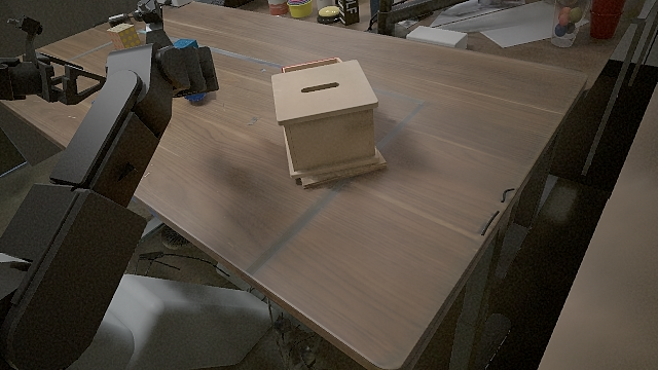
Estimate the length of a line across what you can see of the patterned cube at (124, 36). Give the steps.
True size ≈ 7.7 cm
Opposite edges: (112, 42), (135, 31)
Size in pixels = sqrt((135 - 112)^2 + (42 - 31)^2) = 25 px
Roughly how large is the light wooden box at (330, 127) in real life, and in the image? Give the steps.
True size ≈ 18.0 cm
Opposite edges: (319, 66), (339, 170)
Size in pixels = sqrt((339 - 319)^2 + (170 - 66)^2) = 106 px
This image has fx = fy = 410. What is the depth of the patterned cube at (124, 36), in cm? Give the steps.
Distance from the camera = focal length * true size / size in pixels = 410 * 7.7 / 25 = 126.3 cm
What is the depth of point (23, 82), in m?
0.691
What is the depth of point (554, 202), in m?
1.714
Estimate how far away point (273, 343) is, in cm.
138.9
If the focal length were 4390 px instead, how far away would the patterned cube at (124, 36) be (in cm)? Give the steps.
Distance from the camera = focal length * true size / size in pixels = 4390 * 7.7 / 25 = 1352.1 cm
